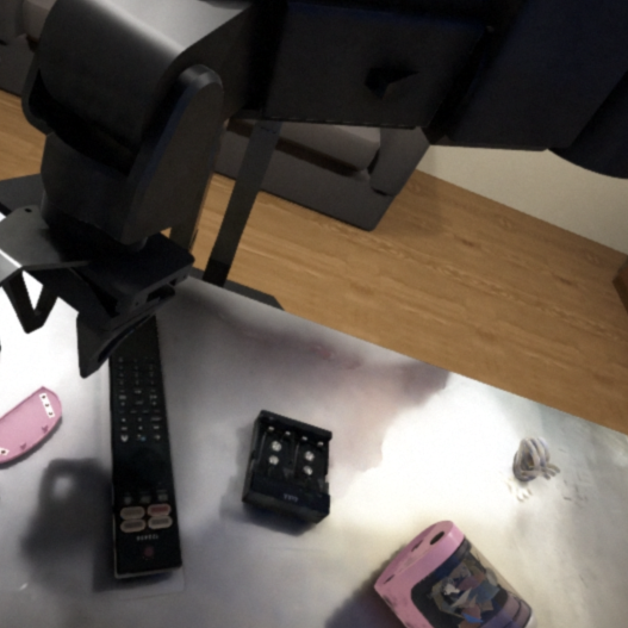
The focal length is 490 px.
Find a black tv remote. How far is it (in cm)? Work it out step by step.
Location: (138, 431)
Edges: (111, 448), (169, 442)
Span in the image = √((169 − 111)² + (448 − 442)²) = 58 px
Physical span ≈ 4.4 cm
Depth = focal length × physical span ÷ span in the image = 490 × 4.4 ÷ 58 = 37.2 cm
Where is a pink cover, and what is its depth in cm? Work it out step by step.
Location: (33, 411)
Edges: (5, 412), (32, 447)
Span in the image = √((32 − 5)² + (447 − 412)²) = 44 px
Physical span ≈ 3.5 cm
Depth = focal length × physical span ÷ span in the image = 490 × 3.5 ÷ 44 = 39.0 cm
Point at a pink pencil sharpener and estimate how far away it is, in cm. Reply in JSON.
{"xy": [451, 538], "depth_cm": 33.8}
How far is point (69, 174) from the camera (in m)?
0.218
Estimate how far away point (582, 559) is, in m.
0.454
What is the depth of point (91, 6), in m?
0.198
